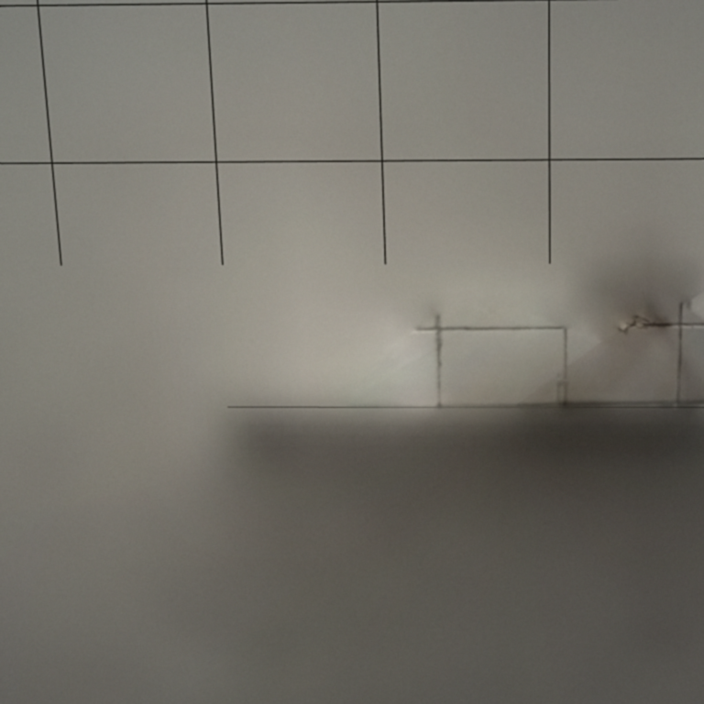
> What is the depth value of the spot at pixel (235, 407), in feet?
14.0 ft.
> I want to know how far the spot at pixel (272, 407) is from the camera. Use feet.
14.0 ft.
> Where along the depth axis is the spot at pixel (347, 407), counting from the camera, in feet?
13.9 ft.
> I want to know how far the spot at pixel (451, 407) is from the camera. Use feet.
13.9 ft.
